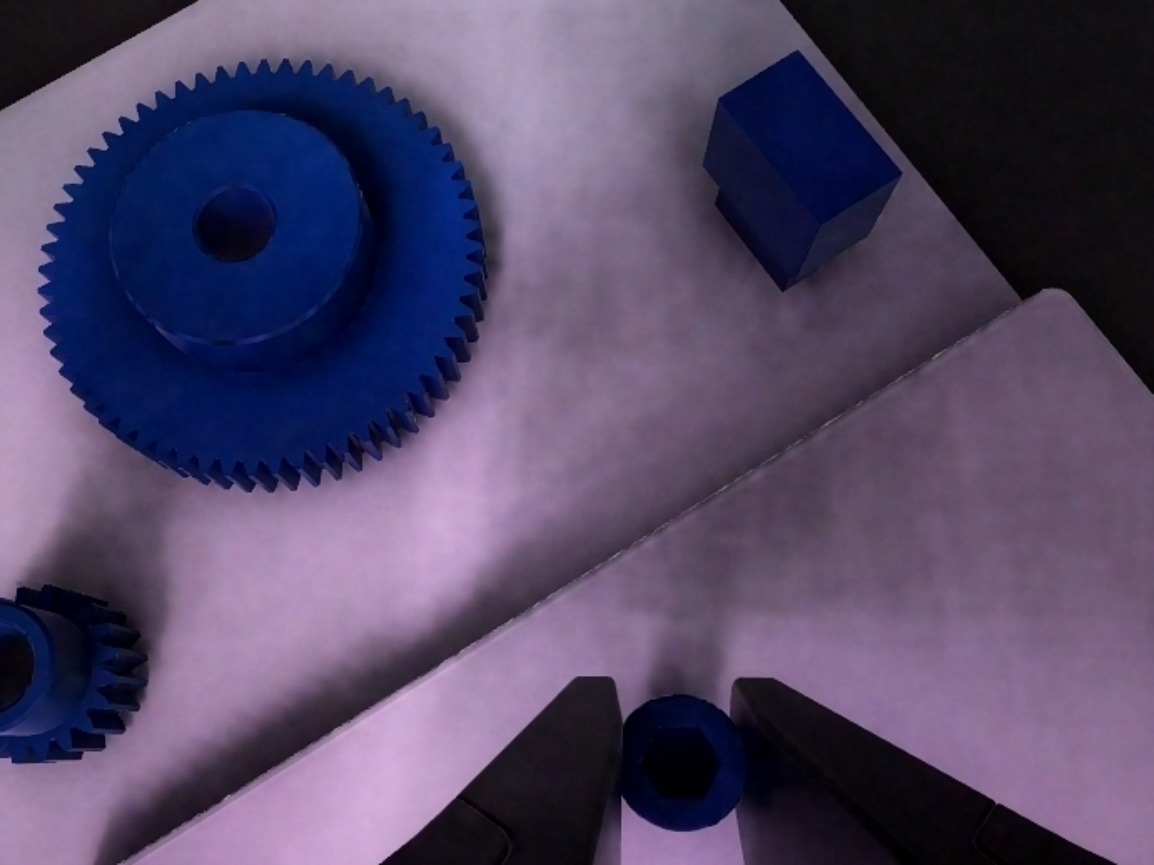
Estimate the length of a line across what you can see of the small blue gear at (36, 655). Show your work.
Real size ~ 2.2 cm
Opposite edges: (33, 589), (41, 763)
Apparent size = sqrt((41 - 33)**2 + (763 - 589)**2) = 174 px
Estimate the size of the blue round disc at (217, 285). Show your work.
Real size ~ 6.2 cm
Opposite edges: (44, 317), (483, 237)
Apparent size = sqrt((483 - 44)**2 + (317 - 237)**2) = 446 px
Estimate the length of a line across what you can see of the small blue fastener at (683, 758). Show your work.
Real size ~ 1.3 cm
Opposite edges: (683, 694), (683, 833)
Apparent size = 833 - 694 = 139 px
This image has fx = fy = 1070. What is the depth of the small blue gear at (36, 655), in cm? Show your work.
Depth = focal length * real size / apparent size = 1070 * 2.2 / 174 = 13.5 cm
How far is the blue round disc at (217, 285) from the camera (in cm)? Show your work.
Depth = focal length * real size / apparent size = 1070 * 6.2 / 446 = 14.9 cm
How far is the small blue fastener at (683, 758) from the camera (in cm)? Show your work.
Depth = focal length * real size / apparent size = 1070 * 1.3 / 139 = 10.0 cm
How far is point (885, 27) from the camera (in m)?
0.169
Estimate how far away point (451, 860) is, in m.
0.066
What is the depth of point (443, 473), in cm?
14.9
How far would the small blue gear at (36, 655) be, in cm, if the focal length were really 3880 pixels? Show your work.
Depth = focal length * real size / apparent size = 3880 * 2.2 / 174 = 49.1 cm
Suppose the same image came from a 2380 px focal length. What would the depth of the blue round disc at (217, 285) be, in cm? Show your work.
Depth = focal length * real size / apparent size = 2380 * 6.2 / 446 = 33.1 cm
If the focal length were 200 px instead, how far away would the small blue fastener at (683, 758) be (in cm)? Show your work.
Depth = focal length * real size / apparent size = 200 * 1.3 / 139 = 1.9 cm
